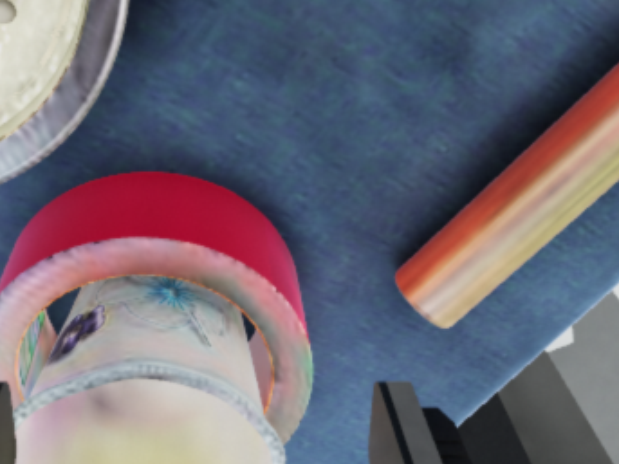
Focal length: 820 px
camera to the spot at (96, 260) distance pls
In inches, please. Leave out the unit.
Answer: 8.8
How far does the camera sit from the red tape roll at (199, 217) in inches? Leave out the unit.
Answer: 9.4
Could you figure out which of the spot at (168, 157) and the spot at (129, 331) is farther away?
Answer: spot at (168, 157)
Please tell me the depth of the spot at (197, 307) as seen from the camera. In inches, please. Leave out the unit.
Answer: 9.2
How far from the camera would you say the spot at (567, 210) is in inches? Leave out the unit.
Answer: 10.0
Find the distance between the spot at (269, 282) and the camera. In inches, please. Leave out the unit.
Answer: 9.2
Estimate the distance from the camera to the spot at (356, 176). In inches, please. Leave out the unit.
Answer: 10.6
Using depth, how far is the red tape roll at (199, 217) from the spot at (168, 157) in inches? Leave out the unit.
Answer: 1.2
